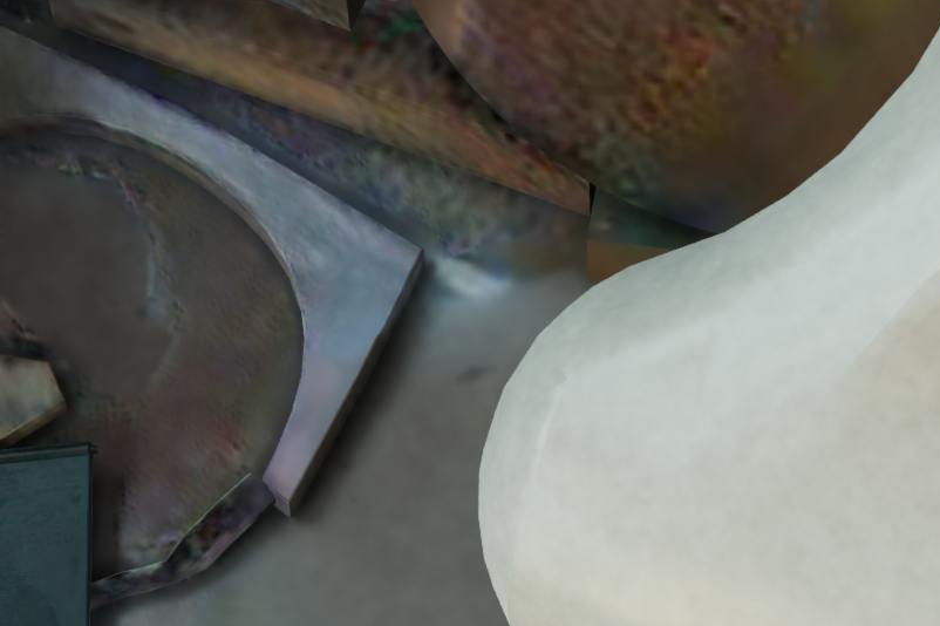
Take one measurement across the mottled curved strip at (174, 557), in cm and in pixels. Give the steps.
True size ≈ 6.3 cm
Opposite edges: (111, 602), (270, 491)
Apparent size = sqrt((270 - 111)^2 + (602 - 491)^2) = 194 px
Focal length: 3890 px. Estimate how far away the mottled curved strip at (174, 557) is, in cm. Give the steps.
Distance from the camera = focal length * true size / apparent size = 3890 * 6.3 / 194 = 126.3 cm
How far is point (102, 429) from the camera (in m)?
1.298
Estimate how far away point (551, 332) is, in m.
0.893
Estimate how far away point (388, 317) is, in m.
1.305
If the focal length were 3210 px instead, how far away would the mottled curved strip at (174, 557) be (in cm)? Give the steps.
Distance from the camera = focal length * true size / apparent size = 3210 * 6.3 / 194 = 104.2 cm
